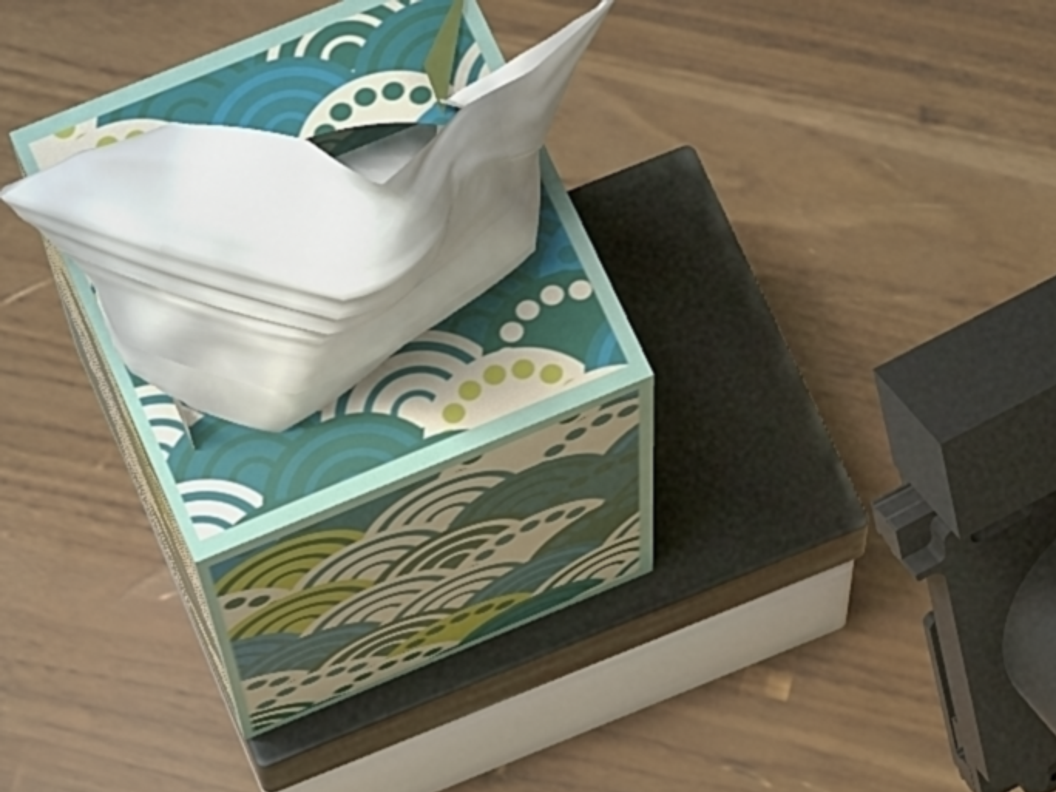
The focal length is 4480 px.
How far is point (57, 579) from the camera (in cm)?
119.9
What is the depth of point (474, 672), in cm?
110.3
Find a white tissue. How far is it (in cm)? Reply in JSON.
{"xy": [210, 275], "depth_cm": 94.1}
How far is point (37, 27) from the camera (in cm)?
125.3
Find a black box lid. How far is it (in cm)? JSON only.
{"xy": [727, 414], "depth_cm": 112.4}
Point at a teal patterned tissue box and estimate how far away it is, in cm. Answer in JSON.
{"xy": [448, 479], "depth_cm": 99.1}
